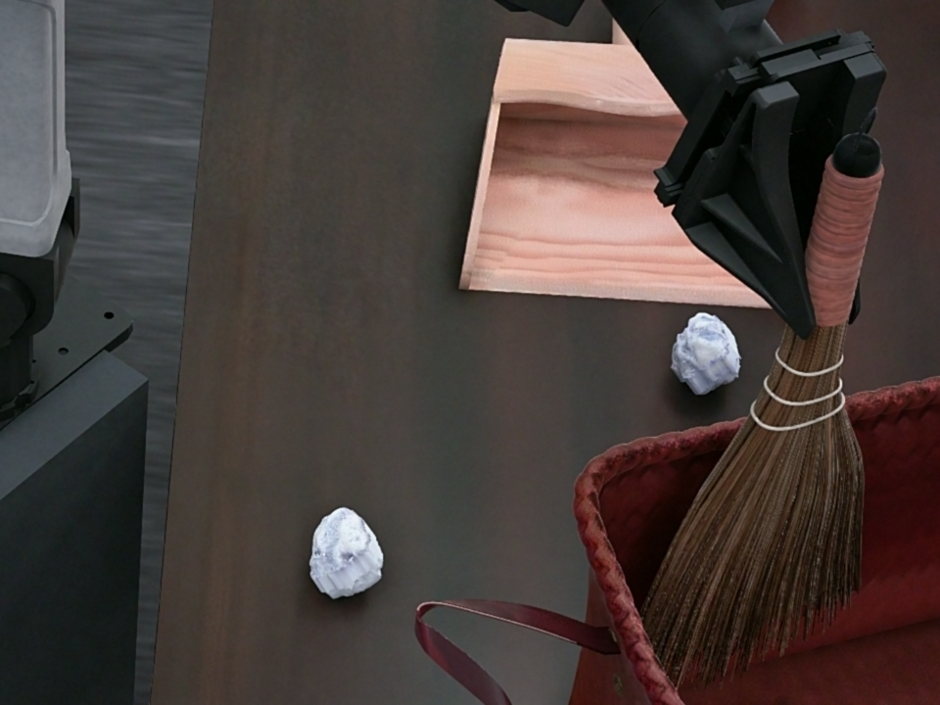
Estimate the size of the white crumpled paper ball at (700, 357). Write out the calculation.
True size: about 4.0 cm
Edges: (676, 375), (732, 334)
Apparent size = sqrt((732 - 676)^2 + (375 - 334)^2) = 69 px
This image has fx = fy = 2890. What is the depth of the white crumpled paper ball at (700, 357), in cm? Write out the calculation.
Distance = focal length * true size / apparent size = 2890 * 4.0 / 69 = 167.5 cm
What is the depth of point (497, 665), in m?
1.554
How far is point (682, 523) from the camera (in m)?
1.402
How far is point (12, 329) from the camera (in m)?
1.574
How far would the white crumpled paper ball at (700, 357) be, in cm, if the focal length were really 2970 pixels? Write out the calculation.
Distance = focal length * true size / apparent size = 2970 * 4.0 / 69 = 172.2 cm
